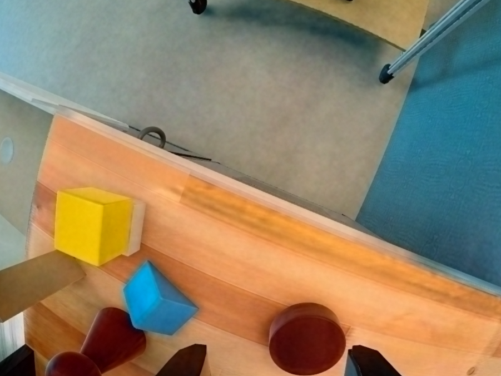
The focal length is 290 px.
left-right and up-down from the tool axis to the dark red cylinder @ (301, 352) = right: 0.012 metres, down: 0.014 metres
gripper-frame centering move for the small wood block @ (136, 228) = left: 0.075 metres, up: 0.050 metres
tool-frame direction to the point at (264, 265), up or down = up
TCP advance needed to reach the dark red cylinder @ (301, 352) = 0.033 metres
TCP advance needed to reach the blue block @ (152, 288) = 0.035 metres
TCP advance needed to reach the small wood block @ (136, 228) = 0.041 metres
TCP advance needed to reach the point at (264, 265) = 0.050 metres
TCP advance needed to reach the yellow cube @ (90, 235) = 0.006 metres
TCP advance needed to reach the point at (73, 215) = 0.006 metres
